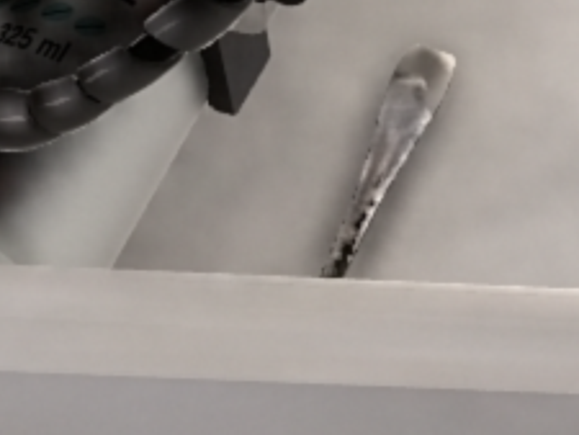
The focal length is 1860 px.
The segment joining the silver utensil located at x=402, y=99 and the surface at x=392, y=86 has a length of 0.6cm.
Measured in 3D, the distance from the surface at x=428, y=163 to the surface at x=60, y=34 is 12.3cm.
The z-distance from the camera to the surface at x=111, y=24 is 41.3cm.
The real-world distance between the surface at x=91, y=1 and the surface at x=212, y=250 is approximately 8.7cm.
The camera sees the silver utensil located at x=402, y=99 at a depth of 49.7cm.
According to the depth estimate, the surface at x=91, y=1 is 41.4cm from the camera.
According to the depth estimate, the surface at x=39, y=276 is 17.8cm from the camera.
